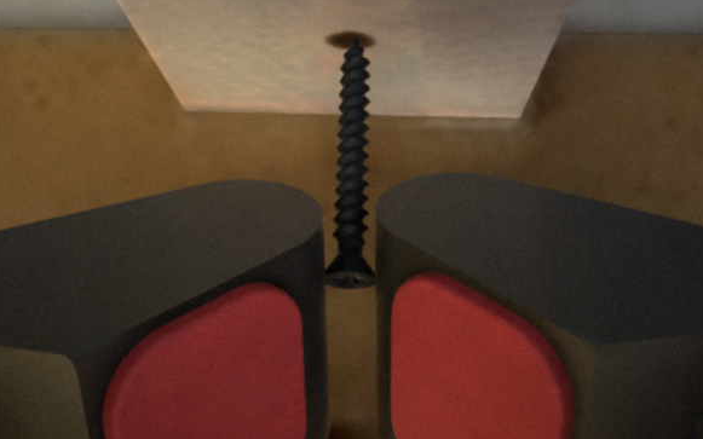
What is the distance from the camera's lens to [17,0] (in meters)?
0.227

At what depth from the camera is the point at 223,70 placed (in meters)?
0.175

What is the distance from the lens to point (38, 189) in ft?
0.642

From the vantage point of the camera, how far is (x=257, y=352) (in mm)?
118

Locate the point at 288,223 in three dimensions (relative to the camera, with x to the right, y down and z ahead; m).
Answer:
(-0.009, 0.000, 0.127)

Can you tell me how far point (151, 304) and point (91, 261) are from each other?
1.4cm

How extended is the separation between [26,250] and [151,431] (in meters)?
0.031

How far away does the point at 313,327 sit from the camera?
0.130 meters

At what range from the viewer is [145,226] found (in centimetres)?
12.6

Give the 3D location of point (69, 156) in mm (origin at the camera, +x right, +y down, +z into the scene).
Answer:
(-60, -13, 197)

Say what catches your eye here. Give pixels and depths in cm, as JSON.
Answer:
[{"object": "black screw", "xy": [350, 256], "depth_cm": 13.5}]

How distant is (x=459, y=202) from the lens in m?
0.132

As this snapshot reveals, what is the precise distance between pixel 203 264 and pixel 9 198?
0.096m

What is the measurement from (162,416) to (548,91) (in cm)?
12.1

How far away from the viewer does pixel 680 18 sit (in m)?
0.221

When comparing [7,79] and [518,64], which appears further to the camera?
[7,79]

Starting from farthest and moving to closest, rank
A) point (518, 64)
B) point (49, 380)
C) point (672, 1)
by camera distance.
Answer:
1. point (672, 1)
2. point (518, 64)
3. point (49, 380)

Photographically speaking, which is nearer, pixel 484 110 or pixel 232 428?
pixel 232 428
